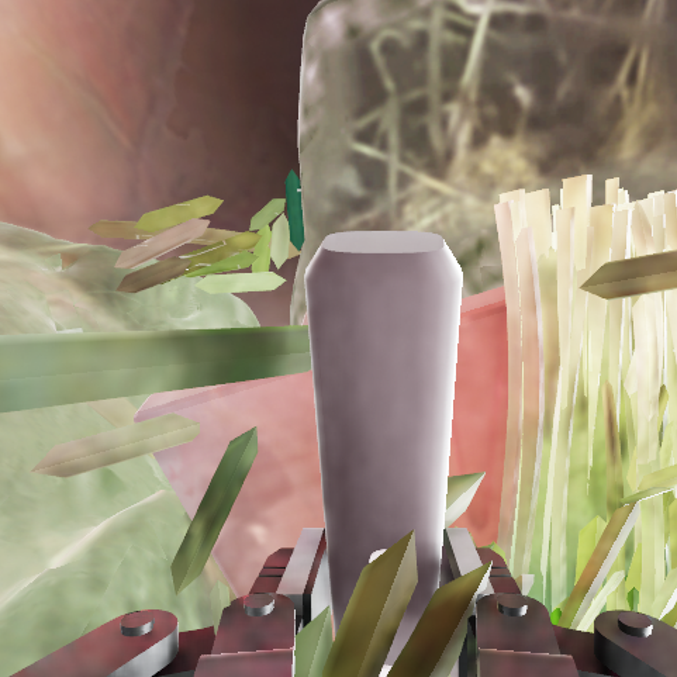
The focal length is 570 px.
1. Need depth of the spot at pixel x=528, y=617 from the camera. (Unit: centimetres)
9.0cm
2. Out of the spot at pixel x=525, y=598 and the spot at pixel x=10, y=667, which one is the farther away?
the spot at pixel x=10, y=667
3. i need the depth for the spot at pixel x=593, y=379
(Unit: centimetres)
18.8cm
